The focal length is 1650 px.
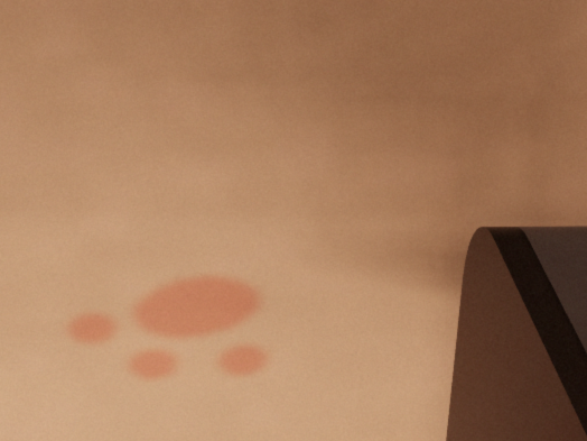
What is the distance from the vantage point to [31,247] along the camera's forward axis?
0.10 metres

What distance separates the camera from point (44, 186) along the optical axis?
9.2 centimetres

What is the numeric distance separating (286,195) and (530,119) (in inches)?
0.55

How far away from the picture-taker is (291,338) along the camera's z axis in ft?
0.34

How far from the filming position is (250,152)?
91 millimetres

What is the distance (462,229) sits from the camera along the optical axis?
0.10m

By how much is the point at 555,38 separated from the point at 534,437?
0.03m

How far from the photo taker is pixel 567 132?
9.2cm

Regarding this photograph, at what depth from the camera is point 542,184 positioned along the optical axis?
94 mm

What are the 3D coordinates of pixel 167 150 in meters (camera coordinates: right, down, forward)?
(-0.007, -0.004, 0.091)

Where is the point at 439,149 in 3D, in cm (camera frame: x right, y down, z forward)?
(0.8, -0.4, 9.2)

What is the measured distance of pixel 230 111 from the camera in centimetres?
8.9

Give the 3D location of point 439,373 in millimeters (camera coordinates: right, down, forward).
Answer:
(9, 10, 105)

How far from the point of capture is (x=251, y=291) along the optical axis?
0.10m

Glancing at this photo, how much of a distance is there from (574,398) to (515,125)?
2.8 centimetres
